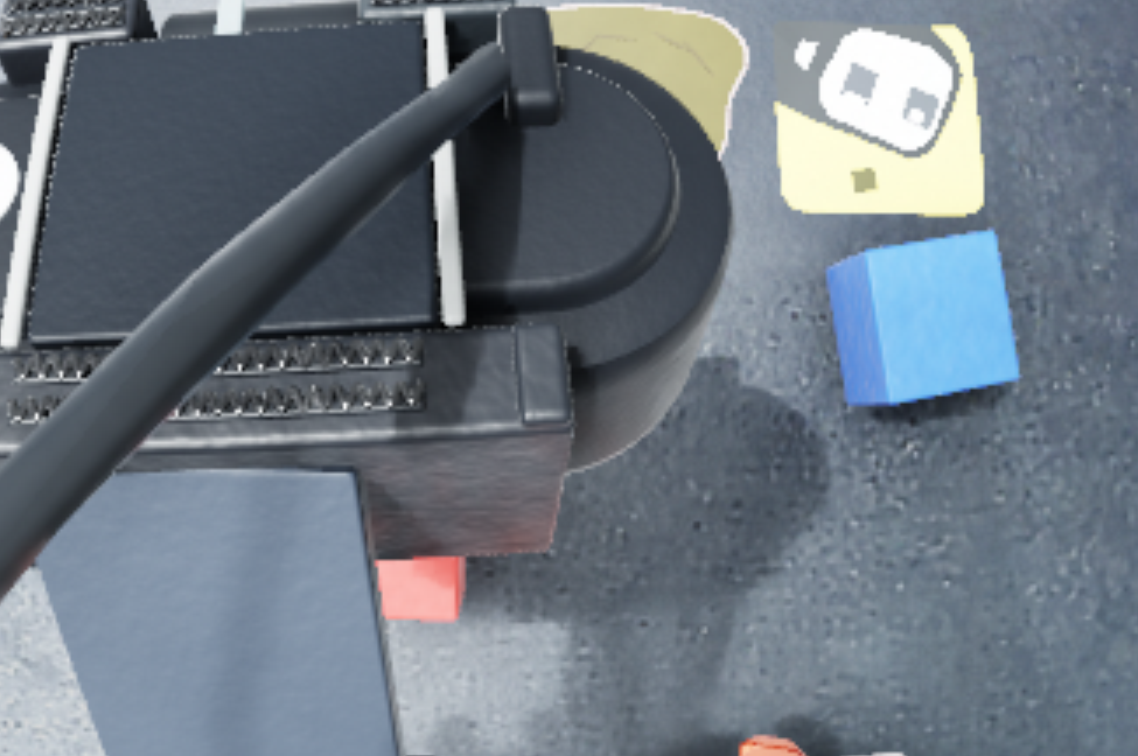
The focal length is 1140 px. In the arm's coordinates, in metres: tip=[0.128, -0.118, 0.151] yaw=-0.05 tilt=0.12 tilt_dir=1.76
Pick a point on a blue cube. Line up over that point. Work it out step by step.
Blue cube: at (936, 348)
Spot straight below the gripper: (464, 667)
Offset right in the picture ≈ 0.092 m
Offset up in the picture ≈ 0.065 m
Picture right, in the arm's axes = (cos(yaw), sin(yaw)) = (cos(-0.05), sin(-0.05)) = (0.999, -0.050)
Picture up, in the arm's axes = (-sin(yaw), cos(yaw)) = (0.050, 0.999)
Move = offset right · picture right + offset up · picture up = 0.092 · (0.999, -0.050) + 0.065 · (0.050, 0.999) = (0.095, 0.060) m
Goal = tip + move = (0.128, -0.118) + (0.095, 0.060) = (0.223, -0.058) m
Distance to move = √(0.095² + 0.060²) = 0.112 m
Lined up before moving (within 0.02 m)? 0.112 ≥ 0.02, so no
